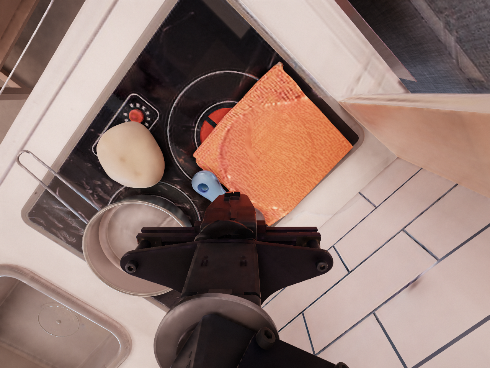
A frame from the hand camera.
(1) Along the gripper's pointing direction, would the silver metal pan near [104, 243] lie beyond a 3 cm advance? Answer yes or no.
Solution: yes
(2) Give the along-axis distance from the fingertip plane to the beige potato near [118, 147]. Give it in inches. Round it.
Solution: Along where the gripper points, the separation between its tips and the beige potato near [118, 147] is 1 in.
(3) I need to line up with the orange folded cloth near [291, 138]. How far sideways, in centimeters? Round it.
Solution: To be in line with the orange folded cloth near [291, 138], the fingertips should slide 5 cm right.
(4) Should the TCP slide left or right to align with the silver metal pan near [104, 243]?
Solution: Relative to my fingers, the silver metal pan near [104, 243] is on my left.
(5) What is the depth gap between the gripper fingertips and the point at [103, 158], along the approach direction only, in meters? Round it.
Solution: Only counting the approach direction, the point at [103, 158] is forward of the fingertip plane by 0.03 m.
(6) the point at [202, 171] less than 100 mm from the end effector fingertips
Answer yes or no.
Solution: yes
